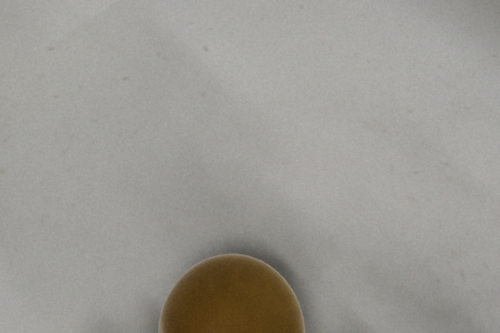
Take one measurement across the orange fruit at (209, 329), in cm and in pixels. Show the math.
Actual size: about 5.7 cm
Edge pixels: (158, 329), (304, 329)
Size in pixels = 304 - 158 = 146 px
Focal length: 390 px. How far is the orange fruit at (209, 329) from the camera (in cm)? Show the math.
Depth = focal length * actual size / size in pixels = 390 * 5.7 / 146 = 15.2 cm
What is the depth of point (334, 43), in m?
0.273
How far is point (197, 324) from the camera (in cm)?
14.1
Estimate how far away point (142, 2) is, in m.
0.292
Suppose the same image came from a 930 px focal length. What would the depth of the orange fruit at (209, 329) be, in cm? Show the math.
Depth = focal length * actual size / size in pixels = 930 * 5.7 / 146 = 36.3 cm
